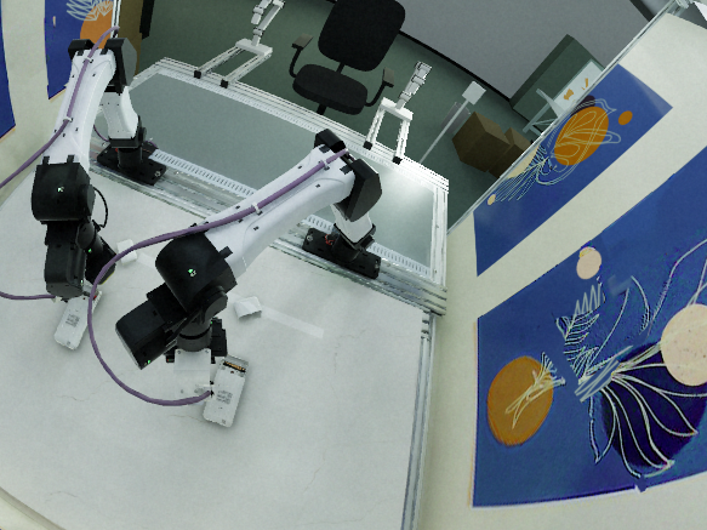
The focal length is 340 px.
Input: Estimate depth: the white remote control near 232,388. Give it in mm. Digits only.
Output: 558
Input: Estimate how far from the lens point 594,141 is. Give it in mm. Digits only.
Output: 553
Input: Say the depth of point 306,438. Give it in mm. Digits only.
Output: 577
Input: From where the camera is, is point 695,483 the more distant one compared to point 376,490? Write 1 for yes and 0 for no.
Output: 0
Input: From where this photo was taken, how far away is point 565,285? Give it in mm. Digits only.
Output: 517
